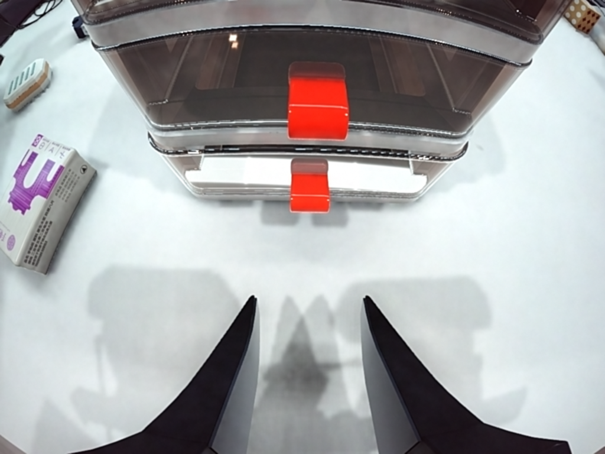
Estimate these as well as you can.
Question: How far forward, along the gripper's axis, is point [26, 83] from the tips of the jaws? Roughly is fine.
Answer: About 0.14 m.

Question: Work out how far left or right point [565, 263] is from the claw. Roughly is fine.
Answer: 0.18 m right.

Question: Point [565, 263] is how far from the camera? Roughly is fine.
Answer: About 0.14 m.

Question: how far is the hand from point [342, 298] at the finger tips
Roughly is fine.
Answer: About 0.03 m.

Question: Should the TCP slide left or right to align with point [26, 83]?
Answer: Left.

